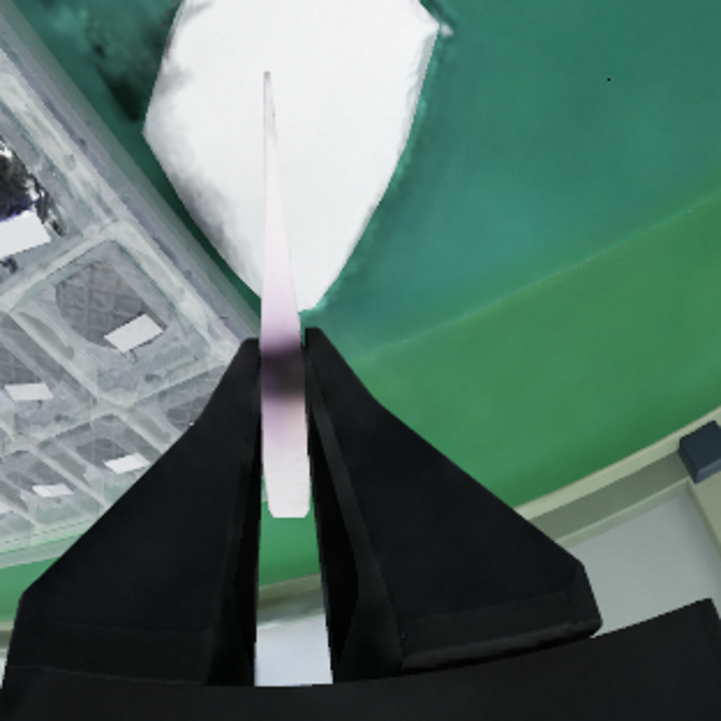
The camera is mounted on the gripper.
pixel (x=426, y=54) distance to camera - 0.167 m
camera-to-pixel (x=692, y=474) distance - 0.385 m
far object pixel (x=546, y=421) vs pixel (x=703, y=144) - pixel (x=546, y=421)
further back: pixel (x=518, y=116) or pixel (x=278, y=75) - pixel (x=518, y=116)
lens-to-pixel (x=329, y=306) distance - 0.244 m
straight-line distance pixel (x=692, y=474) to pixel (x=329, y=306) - 0.327 m
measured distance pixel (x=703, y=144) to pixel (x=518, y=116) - 0.103 m
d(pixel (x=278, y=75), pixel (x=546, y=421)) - 0.264 m
